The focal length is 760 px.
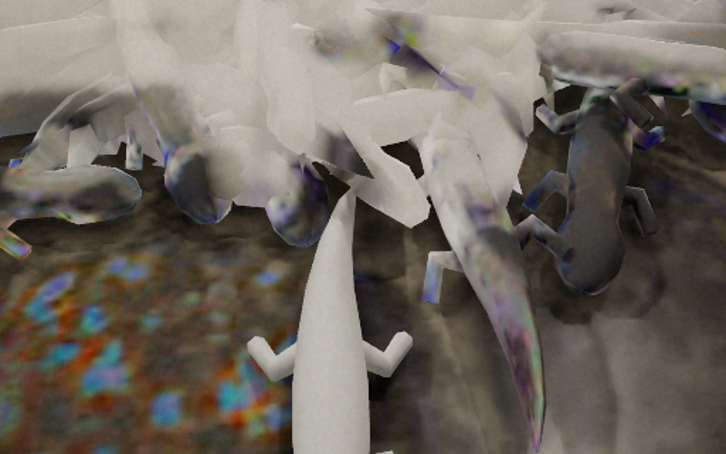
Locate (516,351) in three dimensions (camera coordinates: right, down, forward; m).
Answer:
(0.026, 0.021, 0.129)

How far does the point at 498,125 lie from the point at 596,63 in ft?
0.10

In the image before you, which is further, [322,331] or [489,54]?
[489,54]

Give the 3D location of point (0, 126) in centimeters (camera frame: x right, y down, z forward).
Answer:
(-8.2, -2.3, 17.4)

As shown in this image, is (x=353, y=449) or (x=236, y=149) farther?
(x=236, y=149)

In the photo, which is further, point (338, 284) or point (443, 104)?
point (443, 104)

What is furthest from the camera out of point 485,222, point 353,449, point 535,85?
point 535,85

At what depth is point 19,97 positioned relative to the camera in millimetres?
172

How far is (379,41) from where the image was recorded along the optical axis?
0.18 m

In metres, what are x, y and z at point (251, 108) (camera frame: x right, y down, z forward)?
(-0.024, -0.025, 0.162)

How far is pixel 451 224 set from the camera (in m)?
0.15

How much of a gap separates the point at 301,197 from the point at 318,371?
0.136 ft

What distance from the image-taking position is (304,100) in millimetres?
149

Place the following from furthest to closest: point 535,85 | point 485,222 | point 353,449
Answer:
point 535,85 > point 485,222 > point 353,449

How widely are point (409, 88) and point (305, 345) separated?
6.7 cm

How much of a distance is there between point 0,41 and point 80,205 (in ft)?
0.15

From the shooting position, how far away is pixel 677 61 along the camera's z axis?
0.527 ft

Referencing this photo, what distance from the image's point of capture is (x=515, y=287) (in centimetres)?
13.6

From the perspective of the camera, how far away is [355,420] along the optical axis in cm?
12.5

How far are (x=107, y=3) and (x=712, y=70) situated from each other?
0.441 feet

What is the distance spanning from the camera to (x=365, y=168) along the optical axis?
0.14m

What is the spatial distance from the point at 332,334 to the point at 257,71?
6.7 centimetres

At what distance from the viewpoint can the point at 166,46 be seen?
17.4 centimetres
